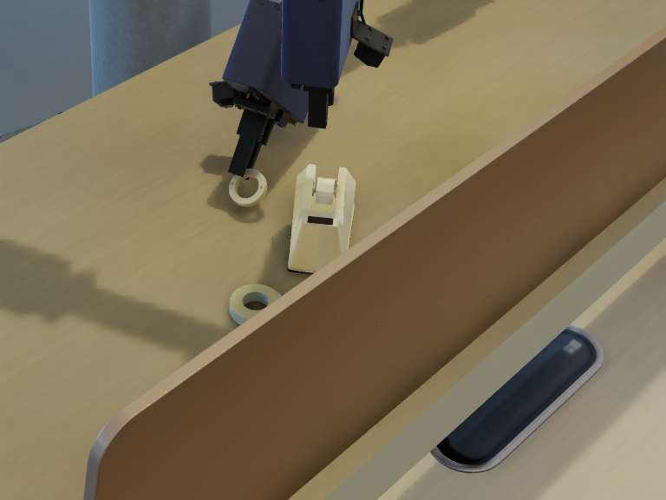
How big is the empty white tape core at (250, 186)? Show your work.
Real size ~ 3.8 cm
Edges: (230, 196), (265, 179)
Size in the image = sqrt((265 - 230)**2 + (196 - 179)**2) = 39 px
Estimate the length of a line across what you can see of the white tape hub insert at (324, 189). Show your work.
Real size ~ 2.4 cm
Edges: (323, 203), (325, 178)
Size in the image = sqrt((325 - 323)**2 + (203 - 178)**2) = 25 px
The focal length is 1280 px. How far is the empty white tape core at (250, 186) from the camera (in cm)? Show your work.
Distance = focal length * real size / size in the image = 1280 * 3.8 / 39 = 124.7 cm
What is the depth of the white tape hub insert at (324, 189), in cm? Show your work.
Distance = focal length * real size / size in the image = 1280 * 2.4 / 25 = 122.9 cm
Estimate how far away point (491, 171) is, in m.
0.832
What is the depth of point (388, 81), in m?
1.458
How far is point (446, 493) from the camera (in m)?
1.020
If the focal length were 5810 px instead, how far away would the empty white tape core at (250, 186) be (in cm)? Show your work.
Distance = focal length * real size / size in the image = 5810 * 3.8 / 39 = 566.1 cm
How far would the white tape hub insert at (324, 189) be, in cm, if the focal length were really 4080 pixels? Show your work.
Distance = focal length * real size / size in the image = 4080 * 2.4 / 25 = 391.7 cm
